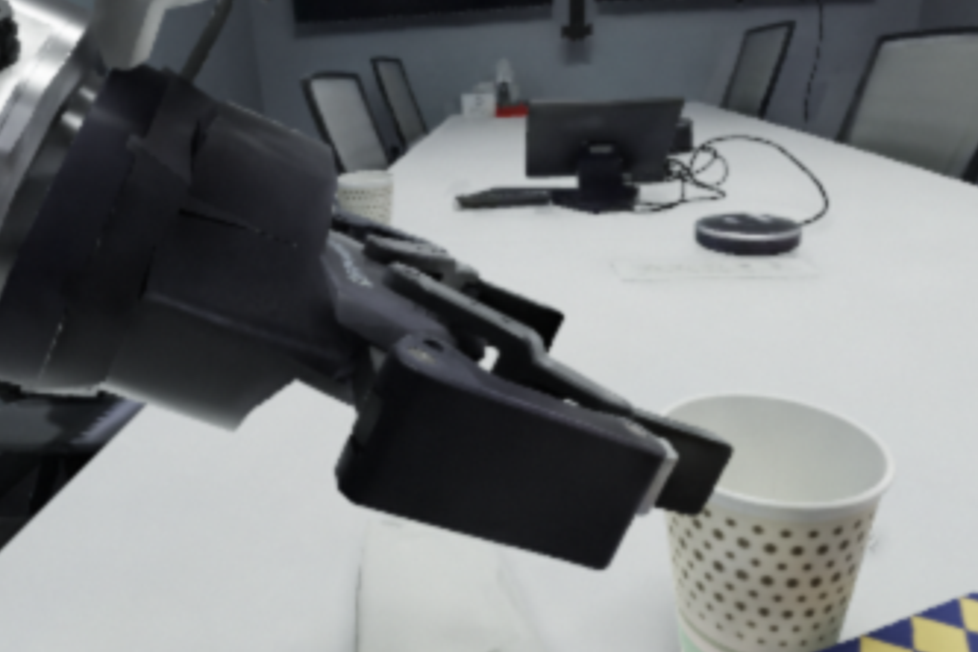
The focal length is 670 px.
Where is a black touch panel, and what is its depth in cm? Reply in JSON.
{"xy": [568, 145], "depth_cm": 118.0}
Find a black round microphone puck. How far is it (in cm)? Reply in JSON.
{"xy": [709, 236], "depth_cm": 89.8}
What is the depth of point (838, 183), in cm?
128.3
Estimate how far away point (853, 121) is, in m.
1.78
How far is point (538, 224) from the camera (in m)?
1.10
